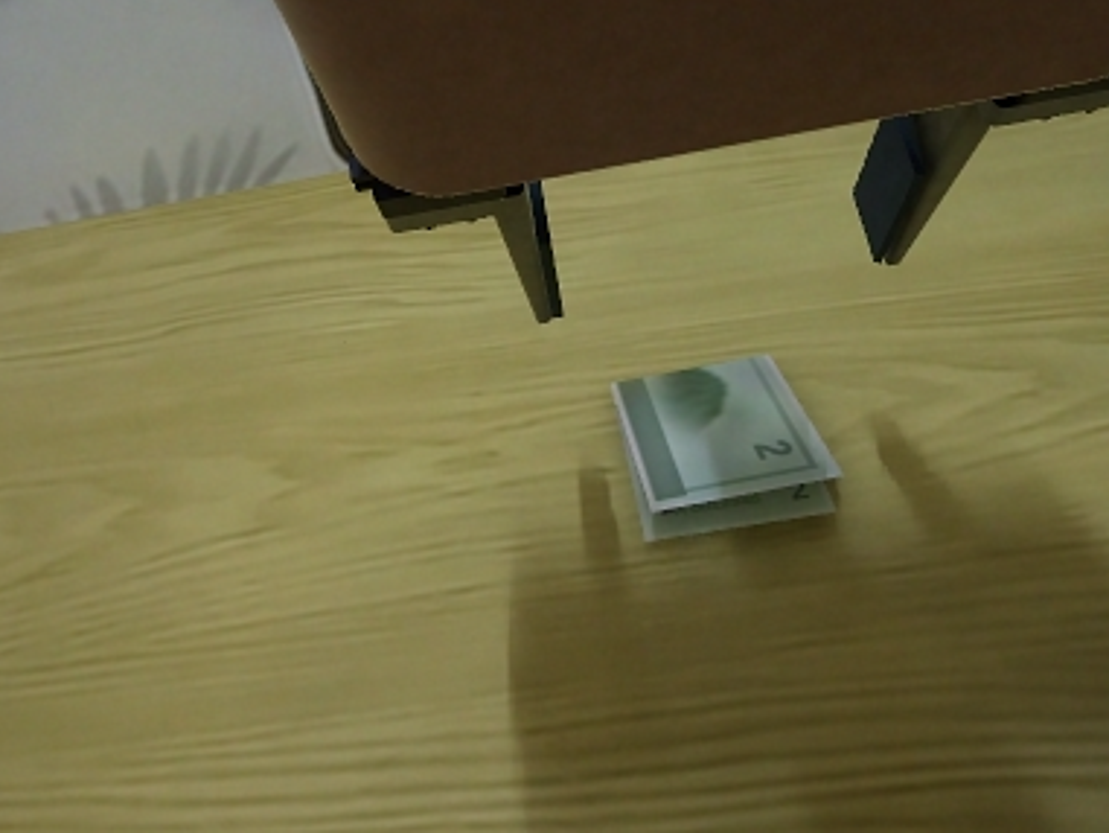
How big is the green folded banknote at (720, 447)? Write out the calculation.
Physical span ≈ 5.5 cm
Opposite edges: (629, 464), (814, 430)
Span in the image = √((814 - 629)² + (464 - 430)²) = 188 px
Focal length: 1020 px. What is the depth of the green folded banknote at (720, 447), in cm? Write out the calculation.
Depth = focal length × physical span / span in the image = 1020 × 5.5 / 188 = 29.8 cm
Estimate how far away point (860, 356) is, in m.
0.33
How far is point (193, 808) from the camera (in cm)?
25.2
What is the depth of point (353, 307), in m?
0.41
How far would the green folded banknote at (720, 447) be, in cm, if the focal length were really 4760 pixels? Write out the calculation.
Depth = focal length × physical span / span in the image = 4760 × 5.5 / 188 = 139.3 cm
